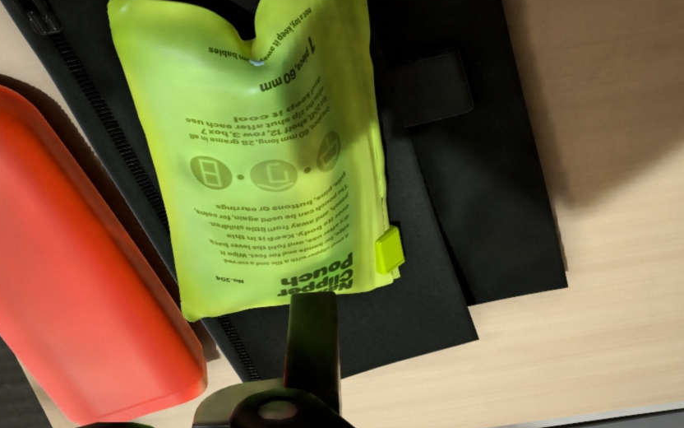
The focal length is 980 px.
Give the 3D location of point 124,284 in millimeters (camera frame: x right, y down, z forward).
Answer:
(-58, 19, 264)

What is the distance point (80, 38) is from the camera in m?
0.213

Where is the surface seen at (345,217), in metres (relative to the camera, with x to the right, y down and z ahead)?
(0.001, 0.001, 0.244)

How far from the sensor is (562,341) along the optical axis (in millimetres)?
323

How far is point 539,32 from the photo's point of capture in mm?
244

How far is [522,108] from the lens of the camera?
25.1 centimetres

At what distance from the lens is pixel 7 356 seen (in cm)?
132.1

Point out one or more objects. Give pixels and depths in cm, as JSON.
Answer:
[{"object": "green packet", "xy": [270, 151], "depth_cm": 21.8}]

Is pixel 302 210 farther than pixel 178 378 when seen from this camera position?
No

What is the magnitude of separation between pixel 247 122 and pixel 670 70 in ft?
0.377

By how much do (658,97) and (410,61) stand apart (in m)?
0.071

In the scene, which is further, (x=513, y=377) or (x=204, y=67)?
(x=513, y=377)

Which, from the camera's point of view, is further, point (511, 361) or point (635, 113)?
point (511, 361)

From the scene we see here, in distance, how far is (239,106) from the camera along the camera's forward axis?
20.8cm

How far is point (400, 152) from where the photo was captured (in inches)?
10.08

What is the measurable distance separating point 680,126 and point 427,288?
0.270ft

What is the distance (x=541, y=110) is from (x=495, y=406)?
4.96 inches

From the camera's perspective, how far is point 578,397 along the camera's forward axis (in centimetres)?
34.4
